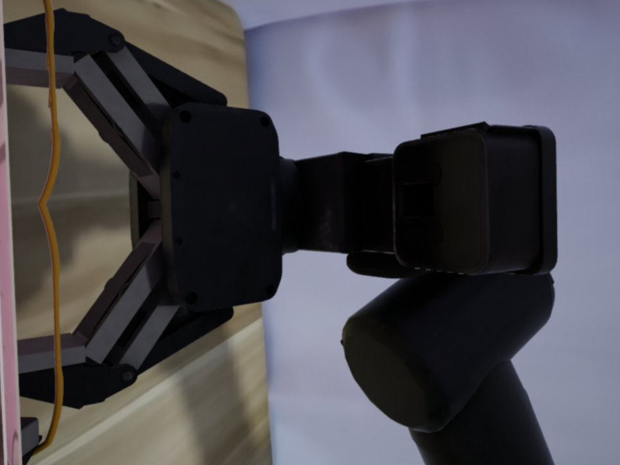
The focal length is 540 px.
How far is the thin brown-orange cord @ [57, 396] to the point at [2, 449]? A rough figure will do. 4 cm.
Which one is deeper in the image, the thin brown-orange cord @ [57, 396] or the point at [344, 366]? The point at [344, 366].
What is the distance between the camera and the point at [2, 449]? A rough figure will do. 9 cm.
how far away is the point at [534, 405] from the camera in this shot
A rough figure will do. 48 cm.
